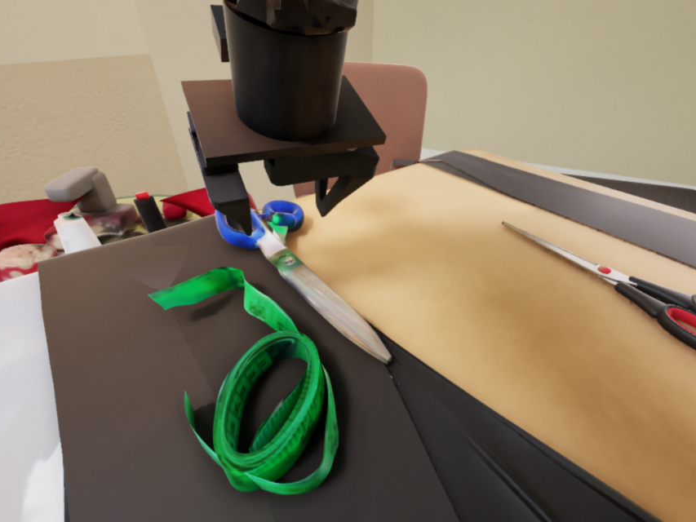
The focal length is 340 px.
which nearer the scissors seen at (x=627, y=286) or the surface at (x=78, y=388) - the surface at (x=78, y=388)
deeper object, the fabric strip seen at (x=689, y=242) vs the coiled green ribbon seen at (x=237, y=392) - the fabric strip
line length the coiled green ribbon seen at (x=237, y=392) to the scissors seen at (x=627, y=286) - 12 inches
